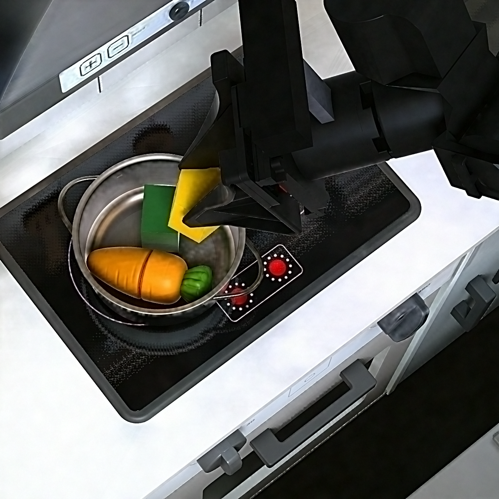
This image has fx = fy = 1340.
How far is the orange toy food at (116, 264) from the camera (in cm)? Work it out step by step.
True span ≈ 3.0 cm
Edges: (111, 287), (121, 246)
Apparent span = √((121 − 111)² + (287 − 246)²) = 42 px
Depth = focal length × true span ÷ apparent span = 1340 × 3.0 ÷ 42 = 95.7 cm
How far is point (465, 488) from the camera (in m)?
1.07
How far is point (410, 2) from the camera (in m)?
0.70
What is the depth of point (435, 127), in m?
0.76
